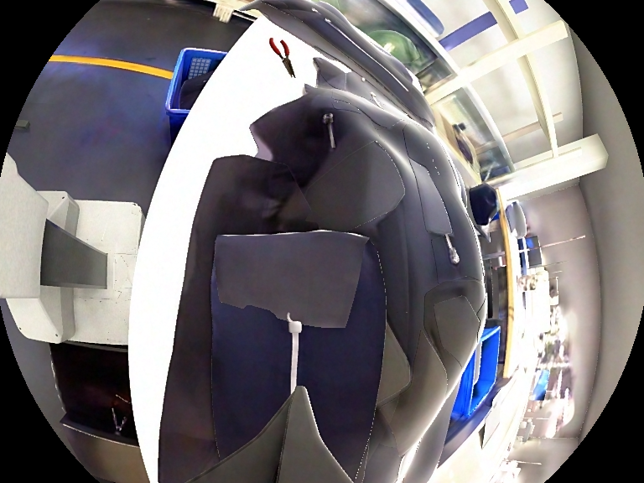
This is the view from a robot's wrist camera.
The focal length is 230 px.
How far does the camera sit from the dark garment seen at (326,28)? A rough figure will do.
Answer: Close to 37 cm.
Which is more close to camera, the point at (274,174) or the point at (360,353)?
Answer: It looks like the point at (360,353) is nearer.
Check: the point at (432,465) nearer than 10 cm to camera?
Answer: no
